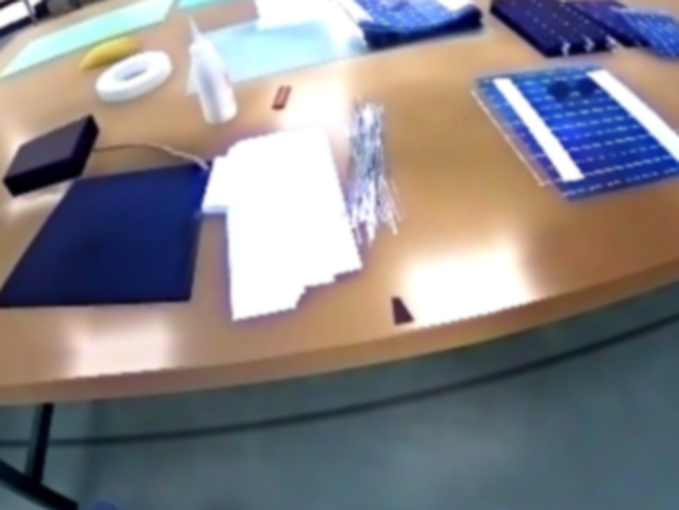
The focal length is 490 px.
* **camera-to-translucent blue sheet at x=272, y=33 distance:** 692 mm
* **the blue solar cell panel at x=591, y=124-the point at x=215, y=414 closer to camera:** the blue solar cell panel at x=591, y=124
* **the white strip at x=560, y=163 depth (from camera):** 399 mm
